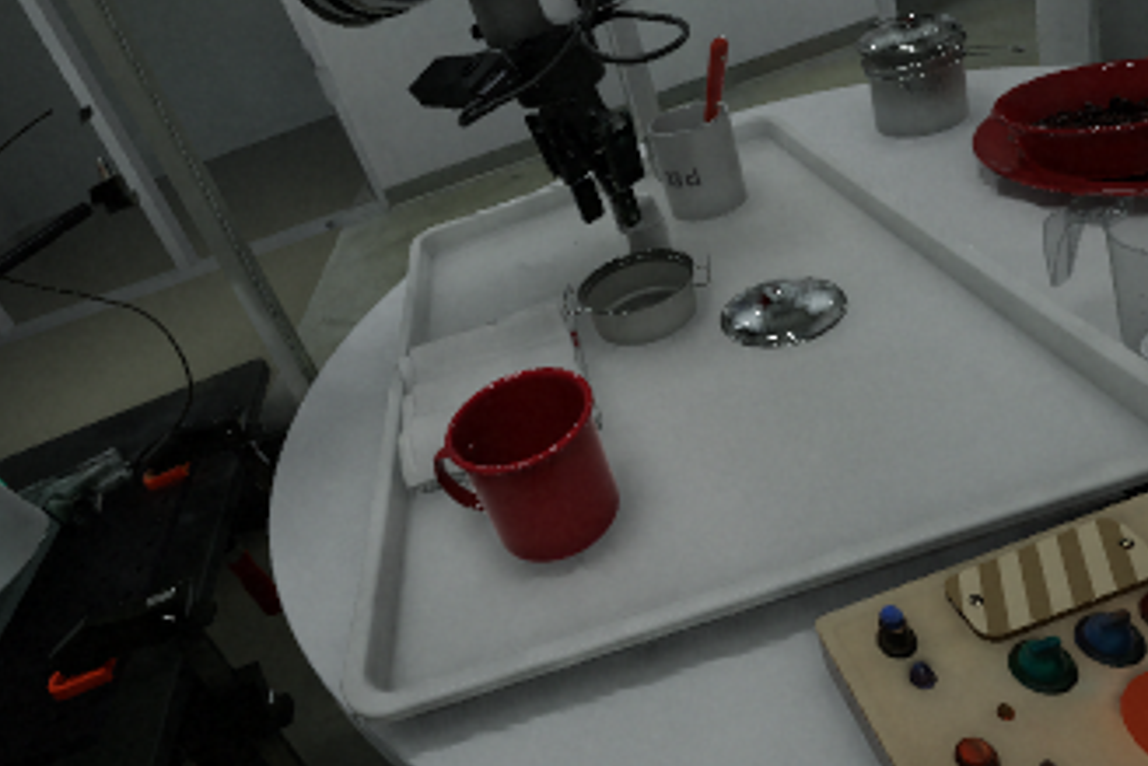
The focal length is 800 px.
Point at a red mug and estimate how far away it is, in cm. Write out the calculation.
Pixel: (505, 456)
Opposite edges: (499, 378), (548, 562)
Size in the image = √((548 - 499)² + (562 - 378)²) = 190 px
Real size ≈ 11.4 cm
Distance = focal length · real size / size in the image = 800 · 11.4 / 190 = 48.0 cm
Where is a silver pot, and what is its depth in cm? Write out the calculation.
Pixel: (638, 299)
Opposite edges: (578, 297), (696, 297)
Size in the image = 696 - 578 = 118 px
Real size ≈ 10.0 cm
Distance = focal length · real size / size in the image = 800 · 10.0 / 118 = 67.8 cm
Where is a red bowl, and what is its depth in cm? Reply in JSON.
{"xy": [1090, 159], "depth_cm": 60.8}
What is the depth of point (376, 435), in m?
0.67
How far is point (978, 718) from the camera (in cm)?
30.0
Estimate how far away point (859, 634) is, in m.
0.34
